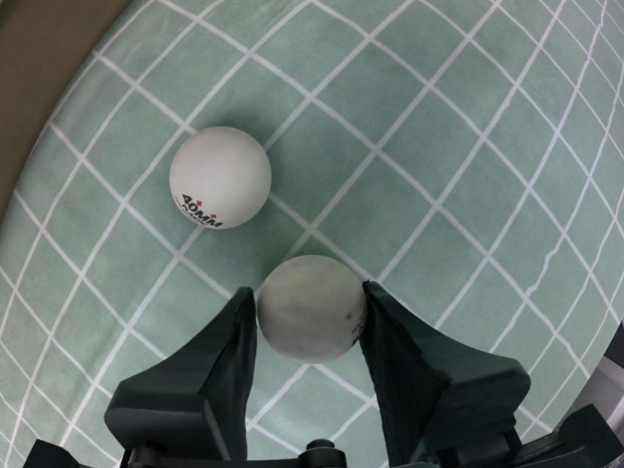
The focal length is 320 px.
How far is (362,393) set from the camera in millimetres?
145

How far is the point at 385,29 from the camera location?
0.467ft

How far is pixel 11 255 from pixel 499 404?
238mm

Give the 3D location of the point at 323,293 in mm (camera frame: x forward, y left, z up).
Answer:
(97, -4, -18)

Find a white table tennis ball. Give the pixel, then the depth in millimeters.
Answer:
(327, 317), 95 millimeters

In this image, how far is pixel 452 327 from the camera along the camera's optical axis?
0.482 feet

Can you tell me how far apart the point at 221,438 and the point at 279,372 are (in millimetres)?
93

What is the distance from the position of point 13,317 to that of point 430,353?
226 mm

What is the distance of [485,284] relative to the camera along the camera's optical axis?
147 millimetres

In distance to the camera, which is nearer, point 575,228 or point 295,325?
point 295,325

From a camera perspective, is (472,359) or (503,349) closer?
(472,359)

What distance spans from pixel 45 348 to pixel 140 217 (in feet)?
0.359

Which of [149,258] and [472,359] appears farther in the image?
[149,258]

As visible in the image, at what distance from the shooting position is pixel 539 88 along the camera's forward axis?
0.485 feet

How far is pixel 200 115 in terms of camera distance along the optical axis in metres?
0.138

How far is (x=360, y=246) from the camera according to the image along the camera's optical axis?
0.143 meters

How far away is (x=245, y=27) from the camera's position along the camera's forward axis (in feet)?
0.450

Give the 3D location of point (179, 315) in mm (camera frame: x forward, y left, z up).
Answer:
(139, 63, -39)
